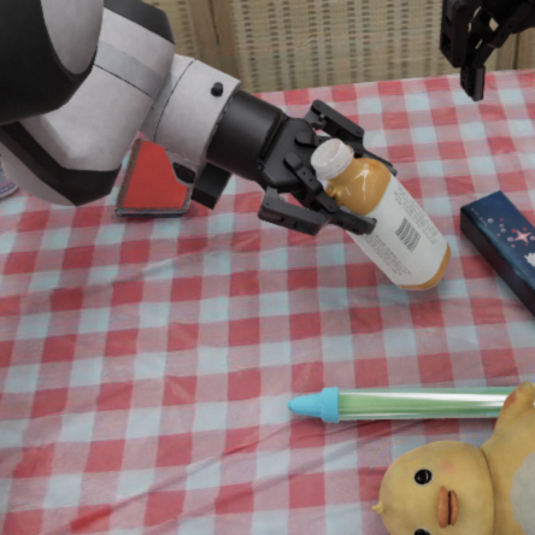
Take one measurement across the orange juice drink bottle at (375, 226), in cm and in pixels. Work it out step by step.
Actual size ≈ 7.0 cm
Edges: (356, 244), (411, 197)
Apparent size = √((411 − 356)² + (244 − 197)²) = 72 px
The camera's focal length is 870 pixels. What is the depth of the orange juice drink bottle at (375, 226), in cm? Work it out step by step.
Distance = focal length × actual size / apparent size = 870 × 7.0 / 72 = 84.6 cm
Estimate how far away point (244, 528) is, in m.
0.720
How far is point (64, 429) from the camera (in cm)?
79.1
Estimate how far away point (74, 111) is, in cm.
67.2
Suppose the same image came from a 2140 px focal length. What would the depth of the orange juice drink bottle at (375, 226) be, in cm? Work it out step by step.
Distance = focal length × actual size / apparent size = 2140 × 7.0 / 72 = 208.1 cm
